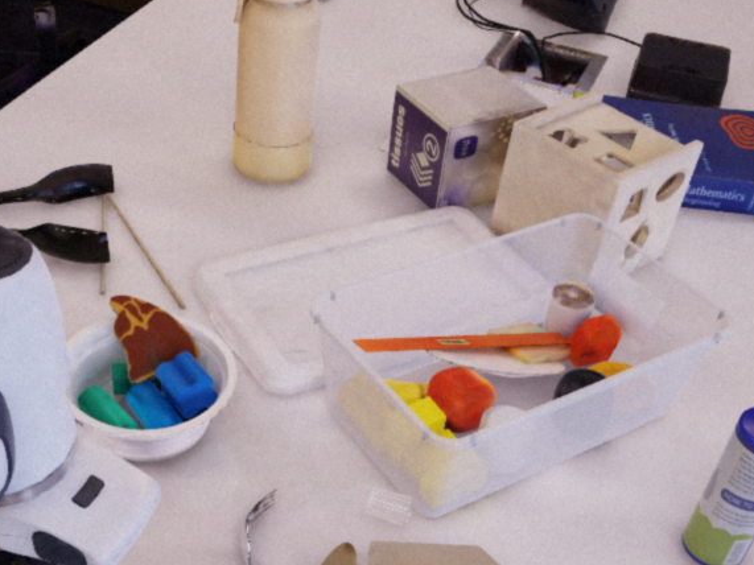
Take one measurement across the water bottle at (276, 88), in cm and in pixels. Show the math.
Actual size ≈ 20.8 cm
Edge pixels: (271, 183), (281, 2)
Size in the image = sqrt((281 - 271)^2 + (183 - 2)^2) = 181 px
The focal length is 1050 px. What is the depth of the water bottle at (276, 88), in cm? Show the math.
Distance from the camera = focal length * actual size / size in the image = 1050 * 20.8 / 181 = 120.7 cm
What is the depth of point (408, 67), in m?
1.492
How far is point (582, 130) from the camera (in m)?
1.111
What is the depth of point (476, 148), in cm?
116.8
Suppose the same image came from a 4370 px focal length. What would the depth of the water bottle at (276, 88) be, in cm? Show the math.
Distance from the camera = focal length * actual size / size in the image = 4370 * 20.8 / 181 = 502.2 cm
